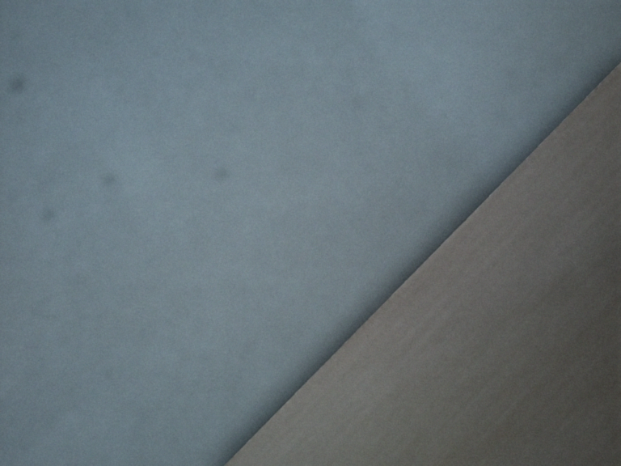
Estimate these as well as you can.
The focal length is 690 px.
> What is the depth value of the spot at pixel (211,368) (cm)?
I'd say 14.8 cm.
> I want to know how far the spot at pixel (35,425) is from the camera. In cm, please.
The depth is 14.8 cm.
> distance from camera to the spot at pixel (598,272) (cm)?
12.8 cm.
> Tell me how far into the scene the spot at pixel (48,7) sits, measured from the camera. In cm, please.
Its depth is about 16.8 cm.
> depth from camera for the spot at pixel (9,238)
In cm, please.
15.7 cm from the camera.
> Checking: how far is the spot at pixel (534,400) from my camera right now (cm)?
12.5 cm, roughly.
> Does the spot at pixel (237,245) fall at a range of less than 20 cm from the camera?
yes
